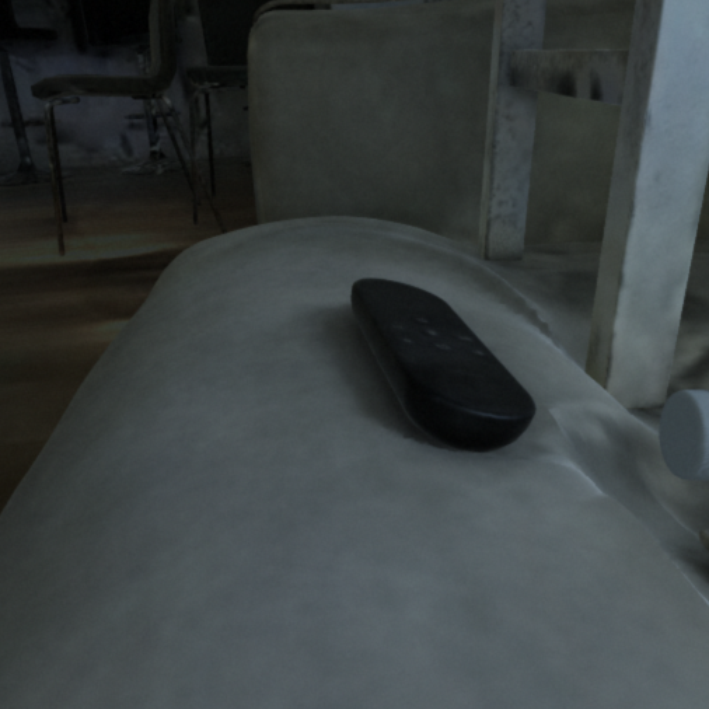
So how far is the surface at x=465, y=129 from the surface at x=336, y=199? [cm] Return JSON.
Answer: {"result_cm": 13.3}
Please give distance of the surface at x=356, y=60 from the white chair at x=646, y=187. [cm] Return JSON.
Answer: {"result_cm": 41.2}
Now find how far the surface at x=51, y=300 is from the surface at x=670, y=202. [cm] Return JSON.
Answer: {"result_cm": 171.1}
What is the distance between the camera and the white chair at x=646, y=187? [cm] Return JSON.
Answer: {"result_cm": 28.8}
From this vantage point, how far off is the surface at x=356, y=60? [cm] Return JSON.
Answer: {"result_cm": 63.4}
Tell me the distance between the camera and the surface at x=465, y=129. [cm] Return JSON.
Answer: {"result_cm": 65.3}
